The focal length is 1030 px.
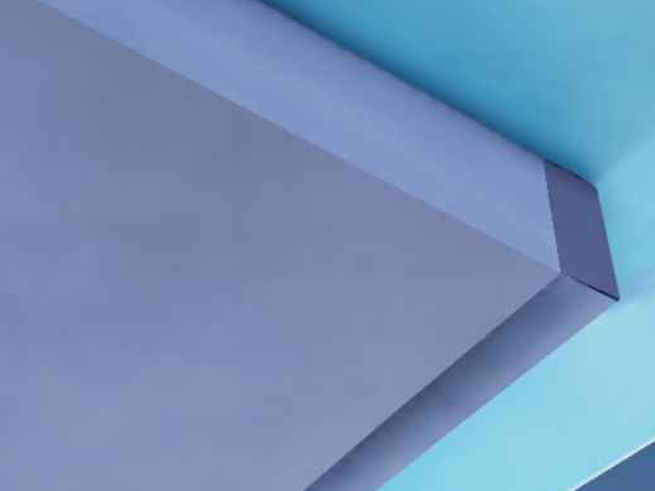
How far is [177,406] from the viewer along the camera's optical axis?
17.9 cm

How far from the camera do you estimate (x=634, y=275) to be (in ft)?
0.637

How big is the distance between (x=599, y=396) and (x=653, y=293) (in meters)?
0.030

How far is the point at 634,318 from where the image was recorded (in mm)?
201

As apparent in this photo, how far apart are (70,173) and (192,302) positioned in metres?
0.028

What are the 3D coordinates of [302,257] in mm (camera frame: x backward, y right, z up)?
(-156, -4, -2)

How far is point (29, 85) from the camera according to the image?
0.464ft

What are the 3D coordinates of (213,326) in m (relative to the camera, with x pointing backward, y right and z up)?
(-0.166, -0.018, -0.013)

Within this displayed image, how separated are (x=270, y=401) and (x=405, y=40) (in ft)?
0.212

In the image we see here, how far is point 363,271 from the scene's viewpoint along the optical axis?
0.514 ft

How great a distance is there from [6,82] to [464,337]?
0.256 ft

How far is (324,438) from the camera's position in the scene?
181mm

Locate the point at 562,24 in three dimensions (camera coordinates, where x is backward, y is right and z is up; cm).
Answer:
(-16.4, 3.8, 3.5)

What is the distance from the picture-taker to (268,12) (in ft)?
0.535

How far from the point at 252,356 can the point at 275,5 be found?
0.187ft

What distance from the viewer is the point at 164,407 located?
7.06 inches

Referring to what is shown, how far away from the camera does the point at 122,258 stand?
15.9 cm

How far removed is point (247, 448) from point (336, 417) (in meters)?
0.018
